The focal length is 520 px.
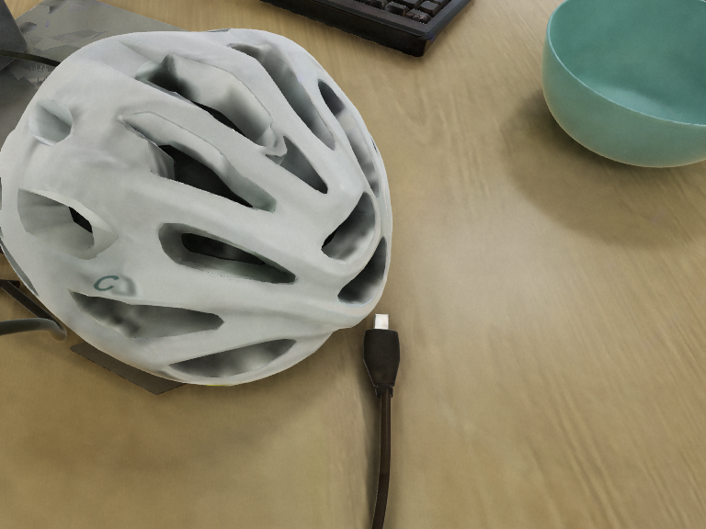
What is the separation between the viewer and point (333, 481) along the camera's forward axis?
0.891 ft

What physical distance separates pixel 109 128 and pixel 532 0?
1.549 ft

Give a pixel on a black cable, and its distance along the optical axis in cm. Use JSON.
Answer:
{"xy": [381, 337], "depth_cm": 30.3}

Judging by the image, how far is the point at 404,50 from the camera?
1.542ft

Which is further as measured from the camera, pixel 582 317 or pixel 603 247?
pixel 603 247

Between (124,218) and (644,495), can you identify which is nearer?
(124,218)

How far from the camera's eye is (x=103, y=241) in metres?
0.23

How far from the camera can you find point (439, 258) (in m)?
0.35

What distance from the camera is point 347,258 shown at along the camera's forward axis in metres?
0.25

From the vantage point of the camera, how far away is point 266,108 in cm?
24.4

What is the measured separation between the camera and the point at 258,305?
239 millimetres

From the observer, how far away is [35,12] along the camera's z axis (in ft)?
1.57

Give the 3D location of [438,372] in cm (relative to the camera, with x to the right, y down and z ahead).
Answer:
(5.1, 6.4, 30.7)

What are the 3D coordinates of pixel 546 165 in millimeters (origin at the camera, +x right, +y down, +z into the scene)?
(151, -77, 404)

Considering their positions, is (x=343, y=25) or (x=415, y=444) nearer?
(x=415, y=444)

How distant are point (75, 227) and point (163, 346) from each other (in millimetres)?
74

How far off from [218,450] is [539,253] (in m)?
0.24

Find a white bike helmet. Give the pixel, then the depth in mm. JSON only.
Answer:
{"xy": [115, 218], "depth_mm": 220}

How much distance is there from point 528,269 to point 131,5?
450mm
